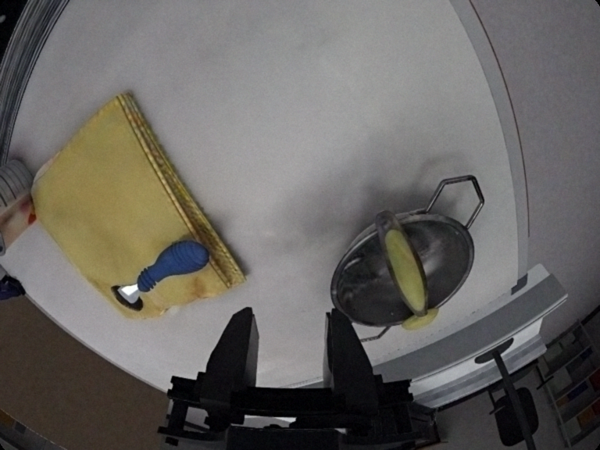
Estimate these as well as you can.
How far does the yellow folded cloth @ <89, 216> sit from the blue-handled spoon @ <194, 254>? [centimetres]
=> roughly 9.5 cm
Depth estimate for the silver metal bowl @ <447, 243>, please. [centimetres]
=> roughly 15.8 cm
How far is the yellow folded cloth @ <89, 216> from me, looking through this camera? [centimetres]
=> roughly 14.1 cm
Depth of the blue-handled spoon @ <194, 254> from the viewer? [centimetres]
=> roughly 13.5 cm
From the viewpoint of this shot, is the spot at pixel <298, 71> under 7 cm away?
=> nope
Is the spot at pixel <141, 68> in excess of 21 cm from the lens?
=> nope
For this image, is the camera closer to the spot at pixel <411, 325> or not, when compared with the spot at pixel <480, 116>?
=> nope
